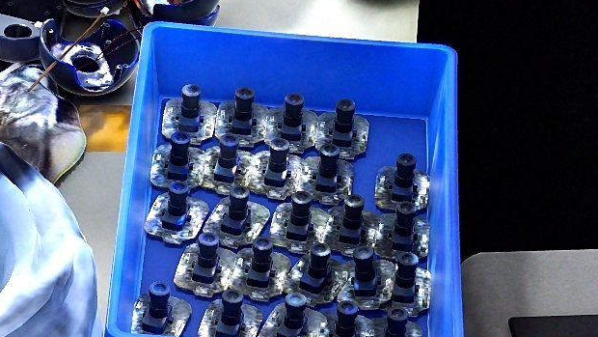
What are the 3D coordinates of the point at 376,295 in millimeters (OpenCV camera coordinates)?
(60, 98, 2125)

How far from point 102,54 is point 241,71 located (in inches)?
4.86

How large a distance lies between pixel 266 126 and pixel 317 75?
0.06m

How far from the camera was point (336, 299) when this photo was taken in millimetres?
2131

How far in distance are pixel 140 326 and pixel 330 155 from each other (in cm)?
23.3

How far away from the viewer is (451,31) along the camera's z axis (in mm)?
3720

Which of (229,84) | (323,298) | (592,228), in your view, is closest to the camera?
(323,298)

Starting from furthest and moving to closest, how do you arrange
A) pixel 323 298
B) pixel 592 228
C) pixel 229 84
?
pixel 592 228 → pixel 229 84 → pixel 323 298

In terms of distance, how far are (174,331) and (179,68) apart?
30.3cm

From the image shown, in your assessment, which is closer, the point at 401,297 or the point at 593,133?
the point at 401,297

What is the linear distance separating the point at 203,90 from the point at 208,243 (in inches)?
9.03

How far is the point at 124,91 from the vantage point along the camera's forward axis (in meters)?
2.32

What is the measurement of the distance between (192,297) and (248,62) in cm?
25.9

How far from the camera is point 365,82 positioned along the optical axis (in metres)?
2.30

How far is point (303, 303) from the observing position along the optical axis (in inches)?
81.49

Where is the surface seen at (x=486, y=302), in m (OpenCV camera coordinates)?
(0.204, 0.146, 2.996)

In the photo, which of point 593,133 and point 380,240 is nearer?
point 380,240

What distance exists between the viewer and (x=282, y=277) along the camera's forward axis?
213.3 cm

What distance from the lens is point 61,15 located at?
7.700ft

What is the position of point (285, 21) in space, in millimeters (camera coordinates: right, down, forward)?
(-11, -129, 2420)

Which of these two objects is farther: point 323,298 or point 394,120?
point 394,120

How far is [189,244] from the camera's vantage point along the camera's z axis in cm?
216.7

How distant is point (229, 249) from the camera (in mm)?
2166
